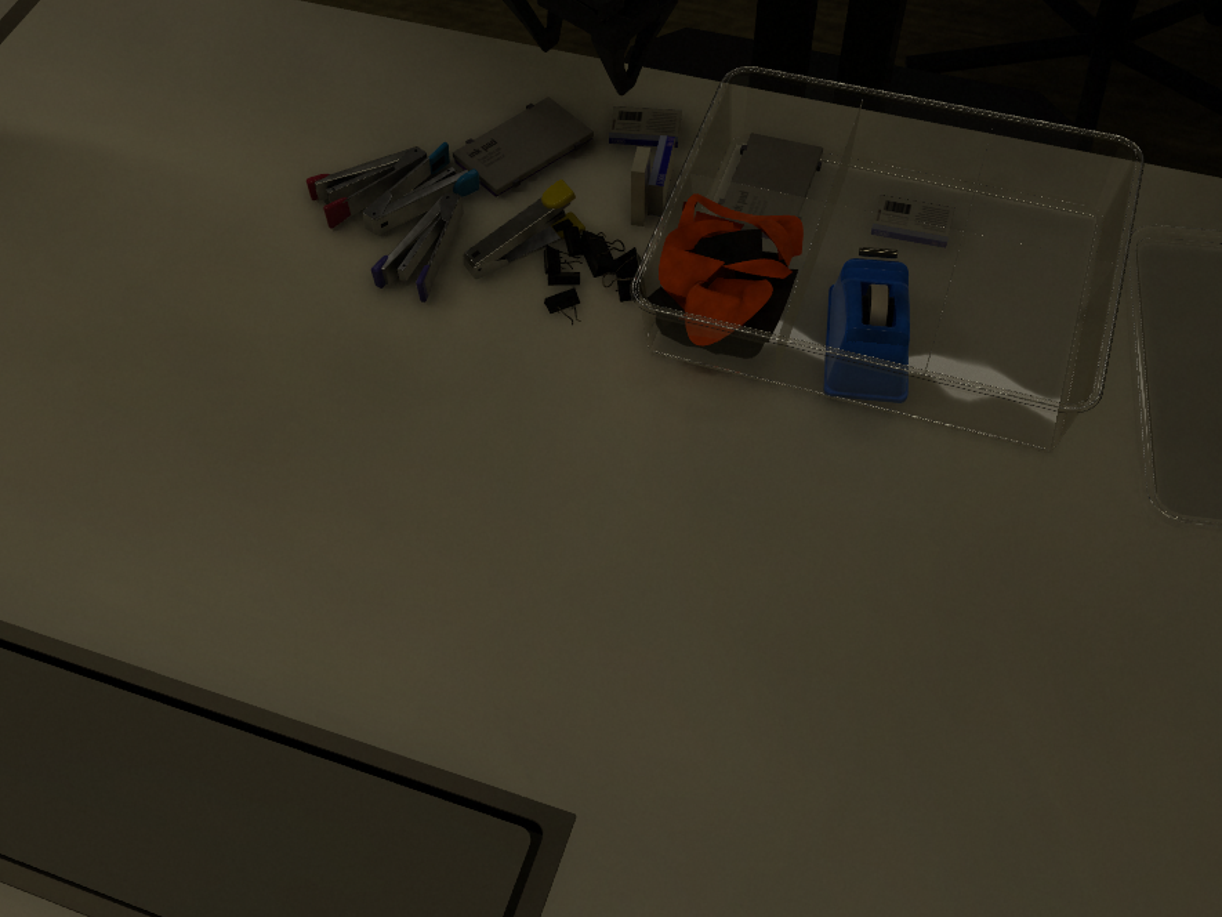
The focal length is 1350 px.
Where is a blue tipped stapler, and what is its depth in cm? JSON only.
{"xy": [399, 203], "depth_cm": 99.8}
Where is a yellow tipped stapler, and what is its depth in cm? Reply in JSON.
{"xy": [522, 238], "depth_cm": 96.8}
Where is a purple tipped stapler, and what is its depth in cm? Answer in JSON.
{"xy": [419, 240], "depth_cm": 97.8}
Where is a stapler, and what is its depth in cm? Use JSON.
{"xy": [355, 196], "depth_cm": 100.6}
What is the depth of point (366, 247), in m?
1.00
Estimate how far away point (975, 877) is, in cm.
71.0
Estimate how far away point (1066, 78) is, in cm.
216.4
